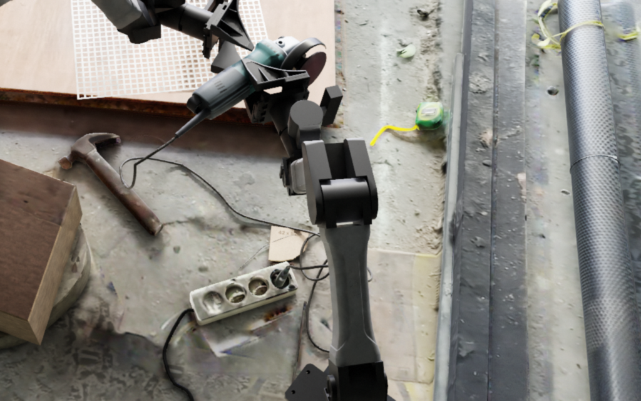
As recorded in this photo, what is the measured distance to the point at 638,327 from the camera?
4.558ft

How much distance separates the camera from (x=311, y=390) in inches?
45.74

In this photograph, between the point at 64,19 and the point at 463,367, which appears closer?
the point at 463,367

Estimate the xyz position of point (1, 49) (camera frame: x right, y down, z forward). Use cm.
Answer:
(-67.4, -32.0, 157.4)

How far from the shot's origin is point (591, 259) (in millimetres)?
1464

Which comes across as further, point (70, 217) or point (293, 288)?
point (293, 288)

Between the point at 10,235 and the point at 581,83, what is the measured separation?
4.034 ft

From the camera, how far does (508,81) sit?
169.0 cm

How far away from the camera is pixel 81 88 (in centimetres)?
155.0

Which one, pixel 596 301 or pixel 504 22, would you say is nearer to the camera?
pixel 596 301

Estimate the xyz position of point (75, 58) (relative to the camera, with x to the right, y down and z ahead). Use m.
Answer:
(-0.522, -0.302, 1.587)

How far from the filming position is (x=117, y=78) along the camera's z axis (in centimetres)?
157.6

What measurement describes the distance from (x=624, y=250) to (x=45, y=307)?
42.80 inches

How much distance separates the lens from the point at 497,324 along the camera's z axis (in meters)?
1.388

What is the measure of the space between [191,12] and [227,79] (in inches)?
6.81

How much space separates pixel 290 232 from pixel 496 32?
712mm

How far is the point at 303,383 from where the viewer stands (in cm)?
116.5
